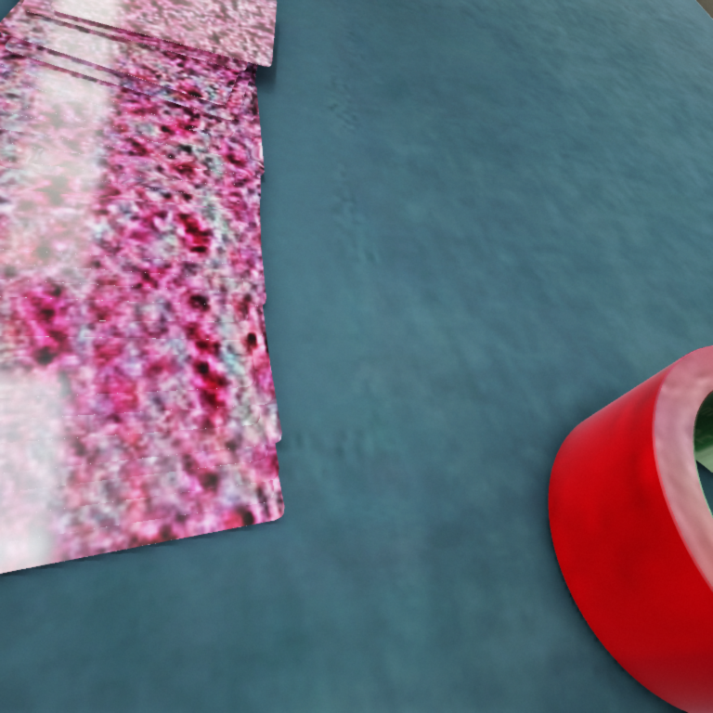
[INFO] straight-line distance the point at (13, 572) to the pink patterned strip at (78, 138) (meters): 0.145
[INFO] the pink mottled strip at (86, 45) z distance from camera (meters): 0.215
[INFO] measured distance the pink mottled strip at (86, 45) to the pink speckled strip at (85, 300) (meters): 0.117
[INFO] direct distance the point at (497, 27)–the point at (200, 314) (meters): 0.288
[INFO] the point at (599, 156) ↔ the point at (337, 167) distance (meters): 0.158
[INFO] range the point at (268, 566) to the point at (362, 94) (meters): 0.218
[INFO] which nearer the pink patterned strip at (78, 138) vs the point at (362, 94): pink patterned strip at (78, 138)
